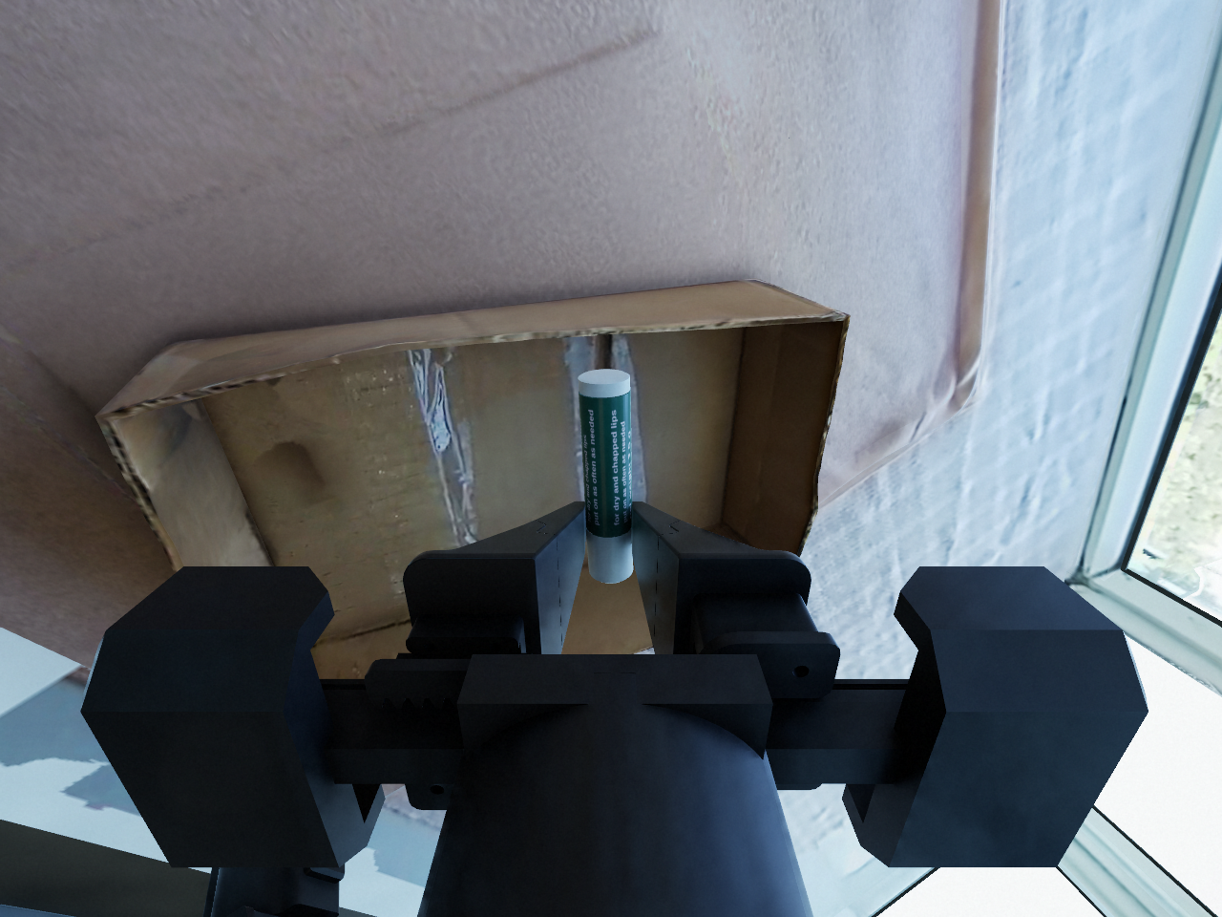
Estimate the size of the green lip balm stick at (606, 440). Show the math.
Real size ~ 5.5 cm
Edge pixels: (603, 368), (610, 536)
Apparent size = sqrt((610 - 603)**2 + (536 - 368)**2) = 168 px
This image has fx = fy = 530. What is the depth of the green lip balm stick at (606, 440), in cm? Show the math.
Distance from the camera = focal length * real size / apparent size = 530 * 5.5 / 168 = 17.4 cm
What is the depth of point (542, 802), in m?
0.069
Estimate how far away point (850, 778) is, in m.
0.103
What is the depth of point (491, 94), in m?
0.198
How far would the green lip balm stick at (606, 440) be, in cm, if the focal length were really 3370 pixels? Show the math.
Distance from the camera = focal length * real size / apparent size = 3370 * 5.5 / 168 = 110.3 cm
